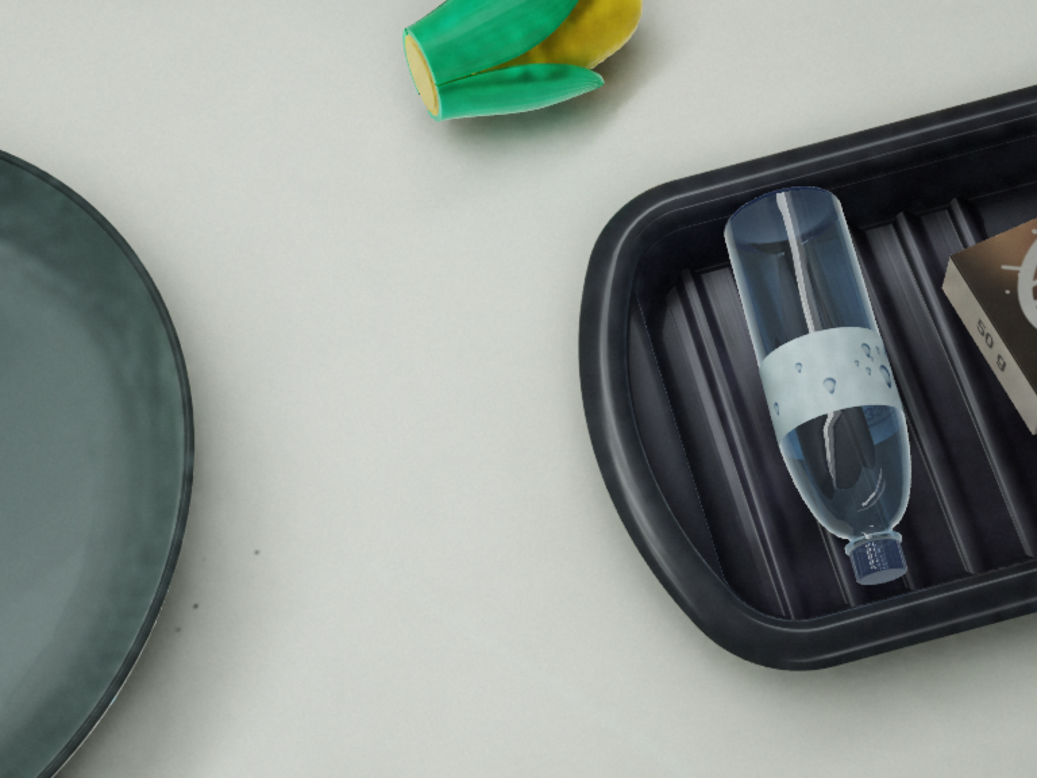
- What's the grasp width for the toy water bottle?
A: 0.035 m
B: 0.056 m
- A
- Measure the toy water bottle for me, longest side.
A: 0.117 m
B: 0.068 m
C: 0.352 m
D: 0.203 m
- A
